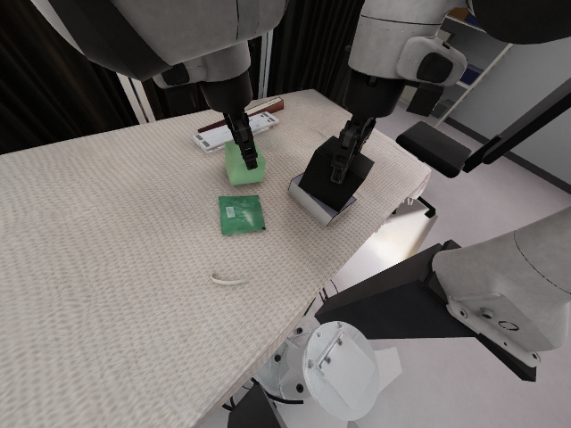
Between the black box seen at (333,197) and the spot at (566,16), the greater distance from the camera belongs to the black box seen at (333,197).
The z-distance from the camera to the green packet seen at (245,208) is 402 mm.
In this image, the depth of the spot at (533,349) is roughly 325 mm.
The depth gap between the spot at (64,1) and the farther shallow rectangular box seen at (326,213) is 302 mm.
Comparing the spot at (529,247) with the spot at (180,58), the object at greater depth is the spot at (529,247).
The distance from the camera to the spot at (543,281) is 269 mm.
